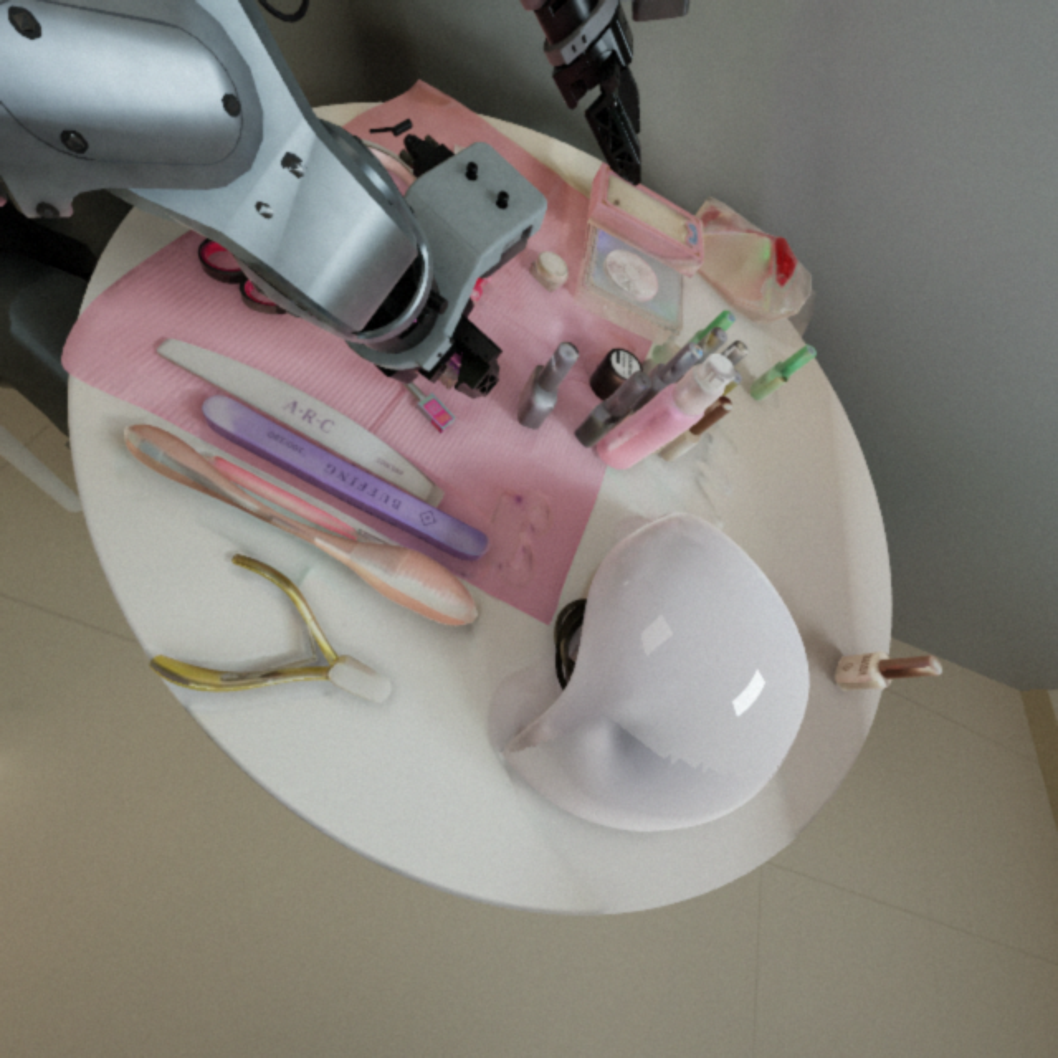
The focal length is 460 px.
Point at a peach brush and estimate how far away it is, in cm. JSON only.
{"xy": [443, 595], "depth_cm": 26.0}
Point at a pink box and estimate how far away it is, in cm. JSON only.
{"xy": [683, 247], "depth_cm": 46.5}
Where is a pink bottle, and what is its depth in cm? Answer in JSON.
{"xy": [653, 419], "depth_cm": 32.9}
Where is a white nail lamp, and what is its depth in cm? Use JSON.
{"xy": [729, 662], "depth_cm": 22.1}
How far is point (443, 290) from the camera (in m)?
0.225
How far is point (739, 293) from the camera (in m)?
0.531
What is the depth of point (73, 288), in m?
0.346
